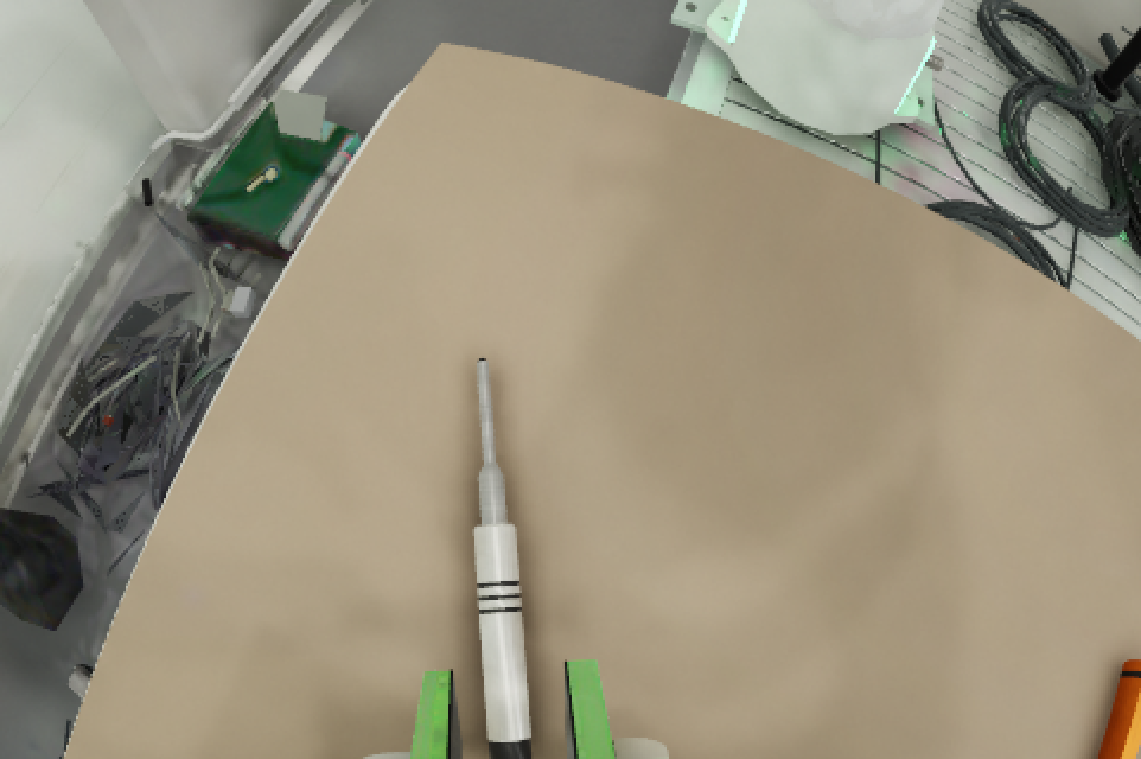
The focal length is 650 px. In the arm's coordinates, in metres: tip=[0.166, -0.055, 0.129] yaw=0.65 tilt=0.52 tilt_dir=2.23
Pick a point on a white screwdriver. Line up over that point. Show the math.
White screwdriver: pixel (504, 606)
Where the gripper would land: (513, 682)
Offset right in the image ≈ -0.002 m
Offset up in the image ≈ 0.023 m
Image right, in the arm's axes = (cos(yaw), sin(yaw)) = (cos(0.65), sin(0.65)) = (0.796, 0.605)
Image up, in the arm's axes = (-sin(yaw), cos(yaw)) = (-0.605, 0.796)
Move = offset right · image right + offset up · image up = -0.002 · (0.796, 0.605) + 0.023 · (-0.605, 0.796) = (-0.016, 0.017) m
New position = tip + move = (0.166, -0.055) + (-0.016, 0.017) = (0.150, -0.038) m
Length of the move = √((-0.016)² + 0.017²) = 0.023 m
Lined up already (within 0.02 m)? 0.023 ≥ 0.02, so no
